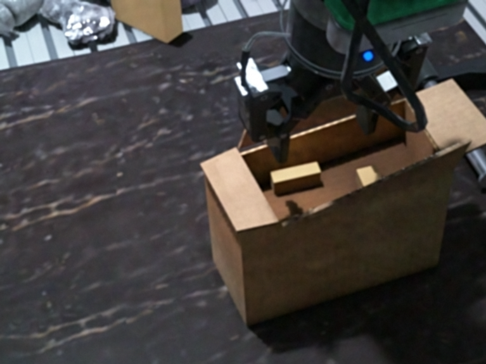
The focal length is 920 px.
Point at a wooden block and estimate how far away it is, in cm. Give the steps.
Position in the image: (289, 182)
Endpoints: (271, 183), (320, 172)
Size in the image = √((320 − 271)² + (183 − 172)²) = 50 px
Actual size ≈ 4.2 cm
Depth = focal length × actual size / size in the image = 920 × 4.2 / 50 = 77.3 cm
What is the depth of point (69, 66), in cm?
101.6
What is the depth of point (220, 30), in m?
1.07
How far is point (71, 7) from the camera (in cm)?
104.4
